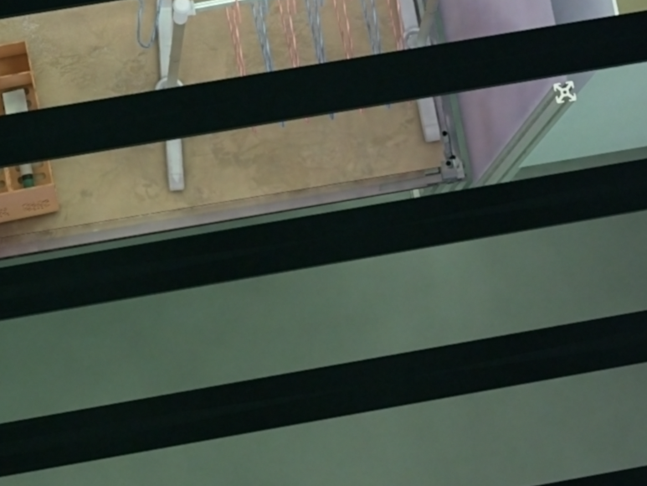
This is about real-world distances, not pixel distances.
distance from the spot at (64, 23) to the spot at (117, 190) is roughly 0.35 meters
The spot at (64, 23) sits 4.22 meters from the camera.
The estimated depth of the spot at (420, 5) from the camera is 4.30 meters.
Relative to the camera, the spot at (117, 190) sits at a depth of 4.18 meters.
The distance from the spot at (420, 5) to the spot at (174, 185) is 0.62 meters.
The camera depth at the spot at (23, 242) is 4.15 meters.
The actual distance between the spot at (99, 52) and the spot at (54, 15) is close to 0.11 meters.
